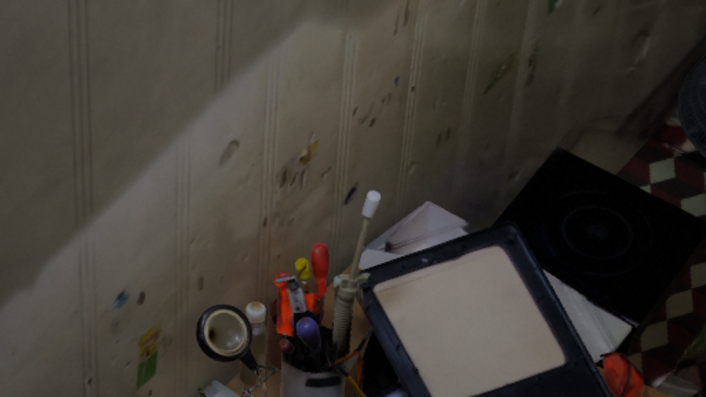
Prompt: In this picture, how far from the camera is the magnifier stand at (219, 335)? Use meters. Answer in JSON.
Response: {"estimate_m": 2.59}

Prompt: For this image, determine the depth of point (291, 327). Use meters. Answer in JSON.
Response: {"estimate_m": 2.73}

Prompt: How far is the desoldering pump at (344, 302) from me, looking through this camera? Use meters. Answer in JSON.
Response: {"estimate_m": 2.68}

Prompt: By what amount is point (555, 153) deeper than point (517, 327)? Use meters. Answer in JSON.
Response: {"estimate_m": 0.51}

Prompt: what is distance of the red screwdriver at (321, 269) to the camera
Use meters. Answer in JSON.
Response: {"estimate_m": 2.78}

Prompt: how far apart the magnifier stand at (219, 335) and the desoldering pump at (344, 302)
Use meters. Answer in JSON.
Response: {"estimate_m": 0.19}

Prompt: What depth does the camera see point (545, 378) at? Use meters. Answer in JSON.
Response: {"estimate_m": 2.79}

